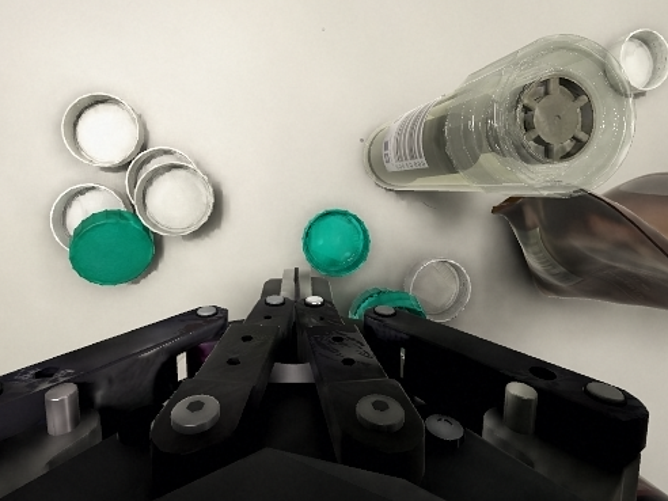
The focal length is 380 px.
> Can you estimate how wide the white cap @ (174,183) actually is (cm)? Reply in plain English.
It measures about 4.1 cm.
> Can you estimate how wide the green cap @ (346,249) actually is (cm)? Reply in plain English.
It measures about 4.0 cm.
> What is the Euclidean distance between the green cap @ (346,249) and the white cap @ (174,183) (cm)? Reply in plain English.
Roughly 10.9 cm in a straight line.
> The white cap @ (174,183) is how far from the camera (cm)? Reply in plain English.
Around 20.6 cm.
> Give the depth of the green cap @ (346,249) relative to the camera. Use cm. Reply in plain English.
Its depth is about 23.3 cm.
